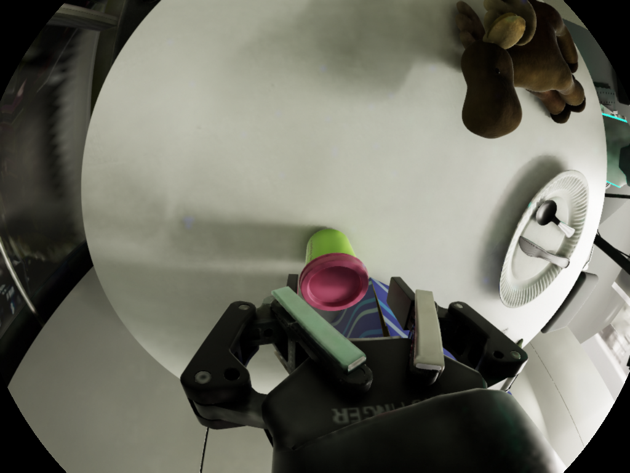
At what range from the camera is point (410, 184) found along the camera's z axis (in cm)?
18.8

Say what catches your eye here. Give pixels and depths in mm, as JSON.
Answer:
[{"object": "black knife", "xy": [529, 250], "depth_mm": 228}, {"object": "black spoon", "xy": [546, 209], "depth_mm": 199}, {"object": "brown plush toy", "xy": [488, 77], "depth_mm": 94}]

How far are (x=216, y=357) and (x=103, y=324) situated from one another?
1.203 meters

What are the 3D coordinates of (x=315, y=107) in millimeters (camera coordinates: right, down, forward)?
(1, -95, 156)

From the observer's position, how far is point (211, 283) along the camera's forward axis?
23.4cm

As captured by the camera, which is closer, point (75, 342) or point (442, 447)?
point (442, 447)

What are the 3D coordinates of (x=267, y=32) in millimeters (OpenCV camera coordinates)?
(-34, -148, 124)

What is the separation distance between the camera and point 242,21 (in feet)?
0.385

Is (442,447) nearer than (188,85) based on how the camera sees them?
Yes

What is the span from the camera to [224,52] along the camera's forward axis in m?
0.129

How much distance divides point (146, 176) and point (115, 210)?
6.4 cm

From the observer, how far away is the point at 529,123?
0.502 ft

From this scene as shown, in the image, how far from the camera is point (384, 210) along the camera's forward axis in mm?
200

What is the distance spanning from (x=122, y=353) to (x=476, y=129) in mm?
1193

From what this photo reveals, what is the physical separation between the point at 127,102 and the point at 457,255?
0.363 m

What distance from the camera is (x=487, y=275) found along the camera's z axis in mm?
249

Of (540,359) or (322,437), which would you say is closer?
(322,437)

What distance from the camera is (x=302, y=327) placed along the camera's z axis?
86 mm
